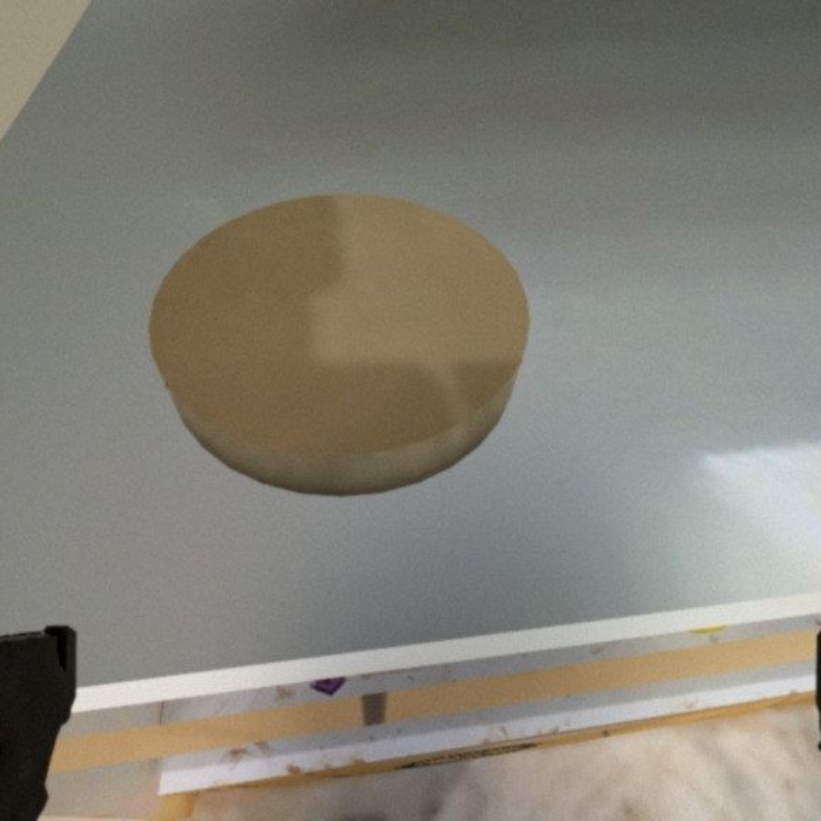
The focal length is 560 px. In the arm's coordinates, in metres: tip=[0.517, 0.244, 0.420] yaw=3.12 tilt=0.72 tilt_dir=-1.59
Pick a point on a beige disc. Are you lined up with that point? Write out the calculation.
Beige disc: pixel (398, 324)
Spot straight below the gripper: (385, 809)
Gap right in the image ≈ -0.003 m
Gap up in the image ≈ 0.089 m
Image right, in the arm's axes = (cos(yaw), sin(yaw)) = (cos(3.12), sin(3.12)) = (-1.000, 0.022)
Image up, in the arm's axes = (-sin(yaw), cos(yaw)) = (-0.022, -1.000)
Move = gap right × image right + gap up × image up = -0.003 × (-1.000, 0.022) + 0.089 × (-0.022, -1.000) = (0.001, -0.089) m
New position = tip + move = (0.517, 0.244) + (0.001, -0.089) = (0.518, 0.155) m
Length of the move = √(0.001² + (-0.089)²) = 0.089 m
Lined up (within 0.02 m)? 0.089 ≥ 0.02, so no
